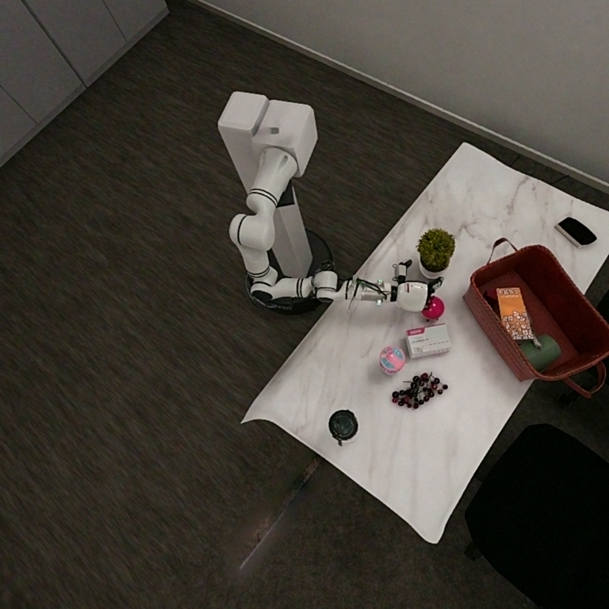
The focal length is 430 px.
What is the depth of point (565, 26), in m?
1.781
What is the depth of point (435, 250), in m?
1.287
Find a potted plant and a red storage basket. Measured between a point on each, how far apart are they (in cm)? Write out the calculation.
Potted plant: pixel (435, 266), depth ≈ 140.1 cm
Red storage basket: pixel (538, 275), depth ≈ 133.8 cm
Offset across the image ≈ 30.6 cm
Depth offset = 140.1 - 133.8 = 6.3 cm
Total distance = sqrt(offset across the image^2 + depth offset^2) = sqrt(30.6^2 + 6.3^2) = 31.2 cm
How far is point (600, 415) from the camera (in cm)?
189.1
